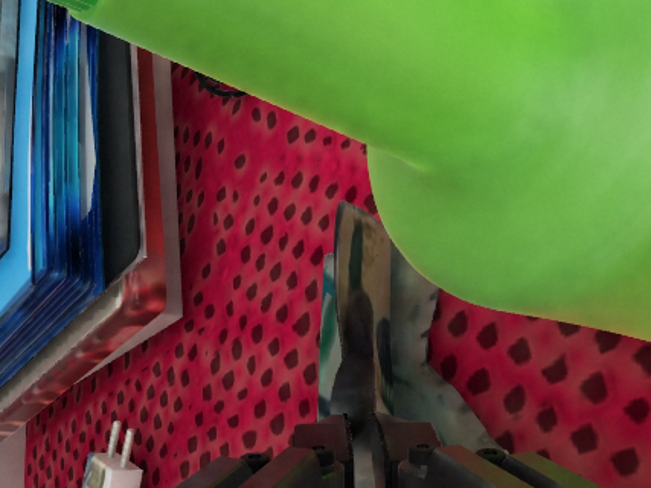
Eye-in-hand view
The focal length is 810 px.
The z-distance from the camera to point (195,260) is 16.1 inches.
Measured from the camera, the blue folder at pixel (63,25) is 17.1 inches away.
A straight line from point (17,449) to the blue folder at pixel (63,25) would be 13.0 inches long.
Measured from the camera, the farther of the white charger plug at pixel (118,475) and point (520,107) is the white charger plug at pixel (118,475).
The image puts point (388,221) at a depth of 6.7 inches.
